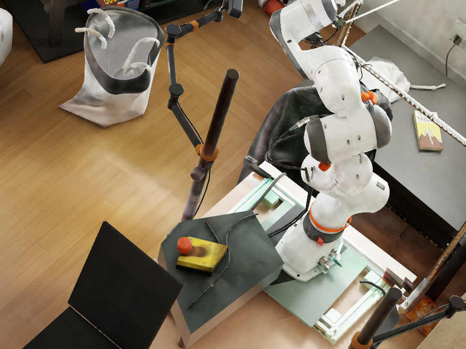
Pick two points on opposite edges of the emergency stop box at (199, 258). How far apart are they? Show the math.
Physical size: about 9.4 cm
Edge pixels: (196, 273), (203, 240)
Apparent size = sqrt((203 - 196)^2 + (273 - 240)^2) = 34 px
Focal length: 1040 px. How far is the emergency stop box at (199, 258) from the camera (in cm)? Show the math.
Distance from the camera = focal length * physical size / apparent size = 1040 * 9.4 / 34 = 287.5 cm
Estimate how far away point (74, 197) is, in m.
3.934
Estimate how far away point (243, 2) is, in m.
4.657
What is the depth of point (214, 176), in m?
4.141
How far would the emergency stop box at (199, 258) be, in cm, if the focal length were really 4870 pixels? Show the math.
Distance from the camera = focal length * physical size / apparent size = 4870 * 9.4 / 34 = 1346.4 cm
